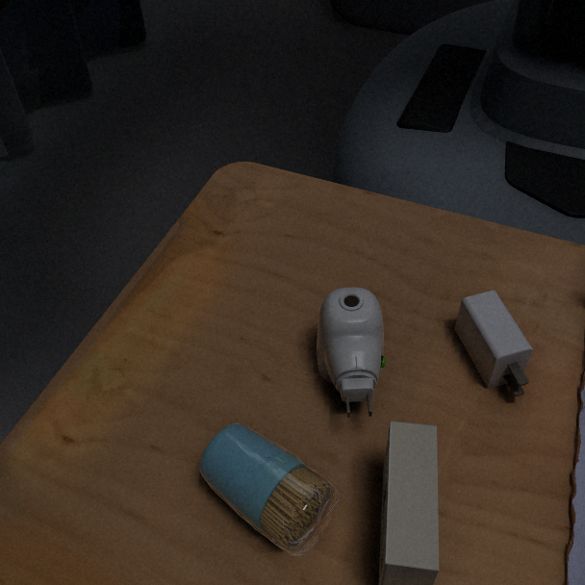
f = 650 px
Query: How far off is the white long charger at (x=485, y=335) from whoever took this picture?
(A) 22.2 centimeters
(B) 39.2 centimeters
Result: B
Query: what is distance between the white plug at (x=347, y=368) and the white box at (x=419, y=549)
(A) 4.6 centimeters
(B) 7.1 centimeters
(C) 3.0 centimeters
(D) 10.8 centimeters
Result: D
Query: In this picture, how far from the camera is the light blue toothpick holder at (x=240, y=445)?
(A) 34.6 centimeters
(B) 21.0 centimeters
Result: A
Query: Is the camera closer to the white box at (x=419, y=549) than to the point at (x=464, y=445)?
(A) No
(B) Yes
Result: B
